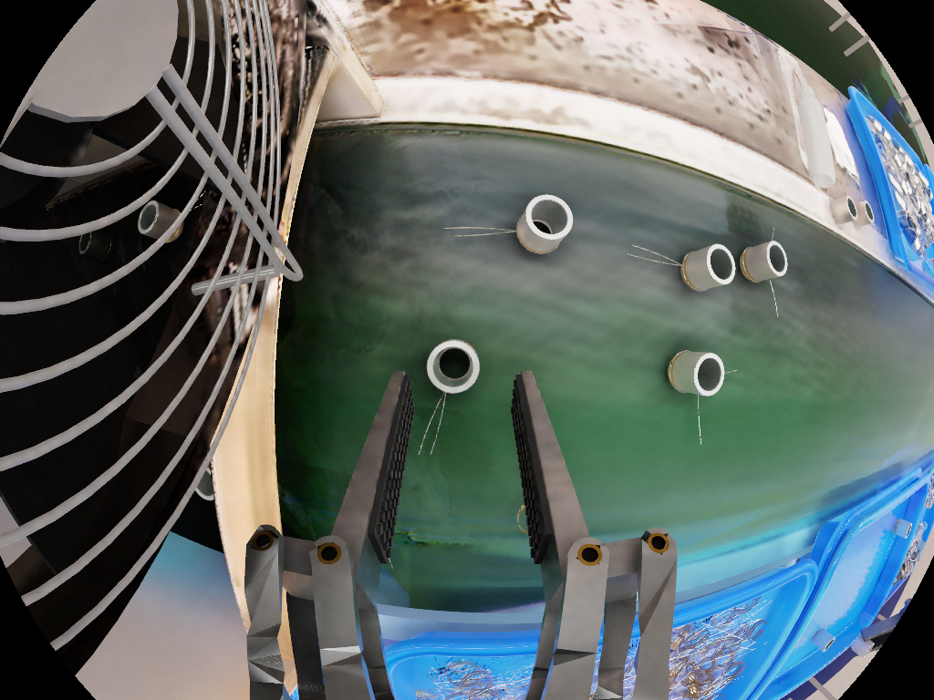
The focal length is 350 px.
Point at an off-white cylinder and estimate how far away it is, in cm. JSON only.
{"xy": [472, 375], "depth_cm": 16.4}
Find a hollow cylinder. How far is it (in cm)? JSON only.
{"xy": [553, 213], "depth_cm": 17.7}
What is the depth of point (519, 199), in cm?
19.5
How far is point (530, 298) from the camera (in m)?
0.20
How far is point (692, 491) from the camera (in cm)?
20.0
